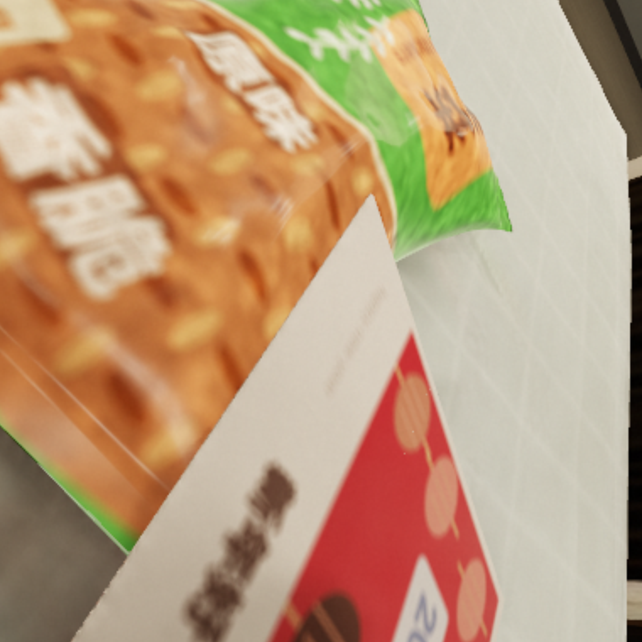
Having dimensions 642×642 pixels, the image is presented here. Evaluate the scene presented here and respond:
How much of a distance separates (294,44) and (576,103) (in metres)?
0.37

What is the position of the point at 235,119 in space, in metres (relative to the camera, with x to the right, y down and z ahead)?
(-0.013, -0.031, 0.098)

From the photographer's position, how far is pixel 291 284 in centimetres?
9.5

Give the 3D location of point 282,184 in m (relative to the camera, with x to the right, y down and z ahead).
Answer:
(-0.006, -0.020, 0.094)

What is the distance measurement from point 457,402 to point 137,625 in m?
0.16

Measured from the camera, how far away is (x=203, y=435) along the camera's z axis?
78 mm

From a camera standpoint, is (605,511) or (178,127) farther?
(605,511)

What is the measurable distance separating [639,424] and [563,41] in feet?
1.38

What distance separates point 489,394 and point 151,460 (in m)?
0.17

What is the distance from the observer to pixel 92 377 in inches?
2.86

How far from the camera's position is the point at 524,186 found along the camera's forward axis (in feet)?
1.01

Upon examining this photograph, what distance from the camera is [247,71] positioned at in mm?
104

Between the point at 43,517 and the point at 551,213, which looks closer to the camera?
the point at 43,517

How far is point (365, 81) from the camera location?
0.13 meters

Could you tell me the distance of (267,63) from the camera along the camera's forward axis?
0.11m

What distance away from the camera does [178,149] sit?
89 millimetres

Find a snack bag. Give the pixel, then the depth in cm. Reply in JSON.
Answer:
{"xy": [191, 132], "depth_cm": 9.1}

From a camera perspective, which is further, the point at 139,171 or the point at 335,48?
the point at 335,48
